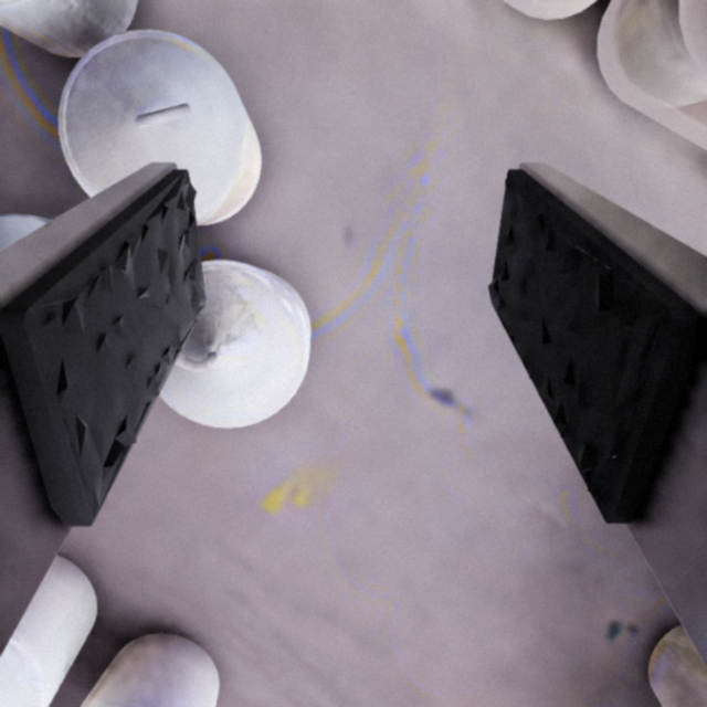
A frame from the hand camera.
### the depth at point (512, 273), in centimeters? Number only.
8

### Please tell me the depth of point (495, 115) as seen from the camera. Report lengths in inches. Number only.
6

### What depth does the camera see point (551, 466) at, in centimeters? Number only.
17

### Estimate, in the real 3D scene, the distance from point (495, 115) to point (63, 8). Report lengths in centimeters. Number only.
10

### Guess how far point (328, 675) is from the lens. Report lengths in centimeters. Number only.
18

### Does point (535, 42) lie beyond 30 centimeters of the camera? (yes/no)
No.

